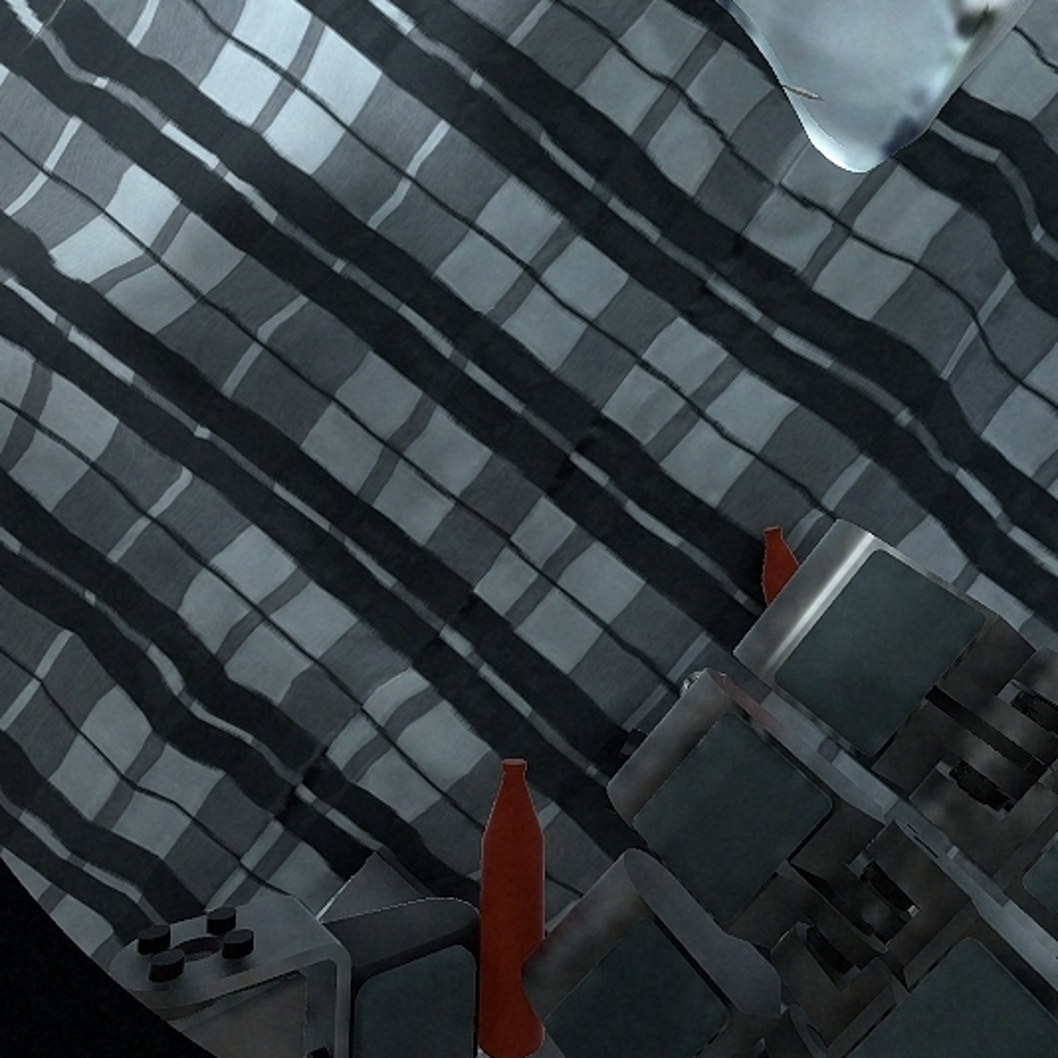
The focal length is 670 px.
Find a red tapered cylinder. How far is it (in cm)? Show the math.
Pixel: (512, 912)
Edges: (479, 910), (544, 910)
Size in the image = 544 - 479 = 65 px
Real size ≈ 1.1 cm
Distance from the camera = focal length * real size / size in the image = 670 * 1.1 / 65 = 11.3 cm
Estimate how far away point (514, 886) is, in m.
0.108
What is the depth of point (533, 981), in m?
0.100
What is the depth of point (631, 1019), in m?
0.091
